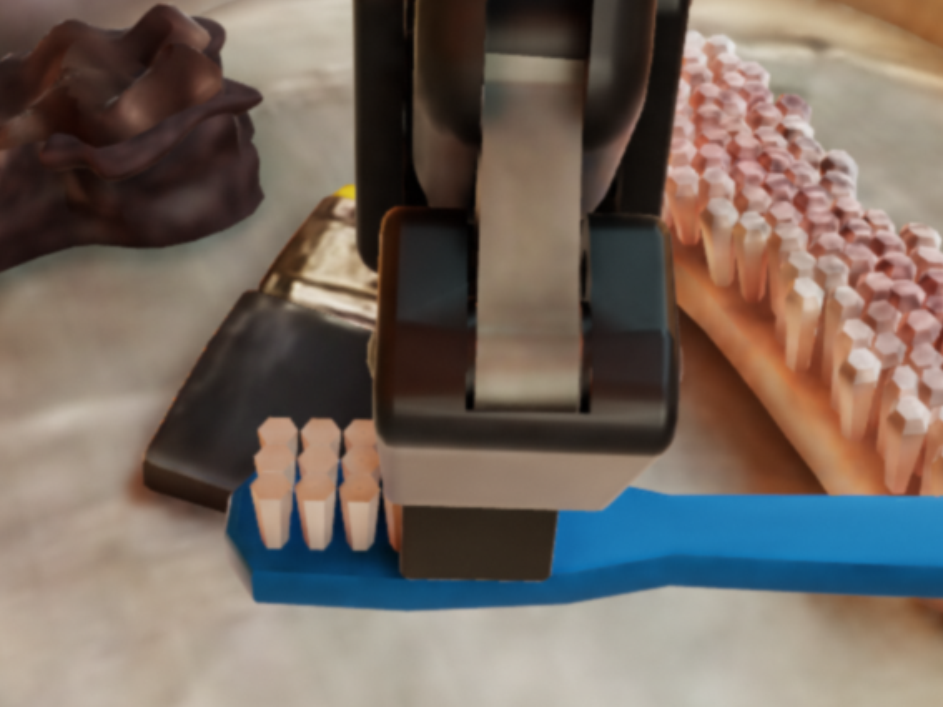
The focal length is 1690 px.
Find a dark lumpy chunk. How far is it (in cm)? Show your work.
Position in the image: (40, 140)
Edge pixels: (53, 28), (93, 244)
Span in the image = √((93 - 53)² + (244 - 28)²) = 220 px
Physical span ≈ 5.0 cm
Depth = focal length · physical span / span in the image = 1690 · 5.0 / 220 = 38.4 cm
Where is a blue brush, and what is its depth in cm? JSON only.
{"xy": [325, 553], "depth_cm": 25.0}
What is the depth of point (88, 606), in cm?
31.6
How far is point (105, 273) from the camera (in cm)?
38.0
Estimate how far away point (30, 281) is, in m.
0.377
